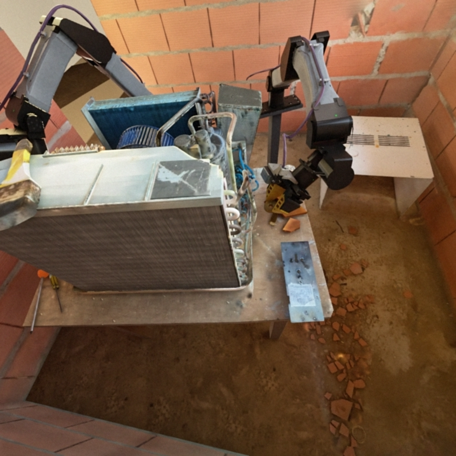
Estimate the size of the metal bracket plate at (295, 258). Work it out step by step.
True size ≈ 19.2 cm
Edges: (296, 241), (307, 321)
Apparent size = √((307 - 296)² + (321 - 241)²) = 81 px
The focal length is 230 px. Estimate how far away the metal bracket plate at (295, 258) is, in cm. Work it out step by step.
Distance = focal length · true size / apparent size = 230 · 19.2 / 81 = 54.5 cm
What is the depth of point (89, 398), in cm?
108.0
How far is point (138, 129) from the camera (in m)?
0.59
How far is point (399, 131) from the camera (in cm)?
131.9
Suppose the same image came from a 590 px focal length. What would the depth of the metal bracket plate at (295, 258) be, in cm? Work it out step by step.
Distance = focal length · true size / apparent size = 590 · 19.2 / 81 = 139.9 cm
